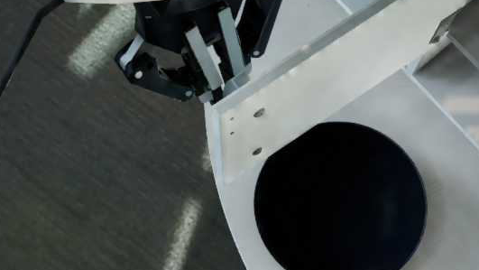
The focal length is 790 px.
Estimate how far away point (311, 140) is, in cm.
82.7
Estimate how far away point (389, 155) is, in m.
0.821
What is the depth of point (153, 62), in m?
0.535
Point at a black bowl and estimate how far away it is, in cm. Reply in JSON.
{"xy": [339, 181], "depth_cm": 85.8}
